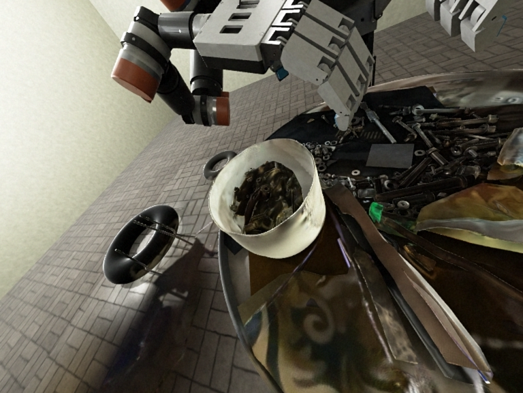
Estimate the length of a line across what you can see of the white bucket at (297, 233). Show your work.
Actual size ~ 17.3 cm
Opposite edges: (252, 145), (279, 258)
Size in the image = sqrt((279 - 252)**2 + (258 - 145)**2) = 116 px
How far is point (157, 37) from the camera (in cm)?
30.8
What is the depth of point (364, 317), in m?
0.17
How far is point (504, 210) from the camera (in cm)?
17.7
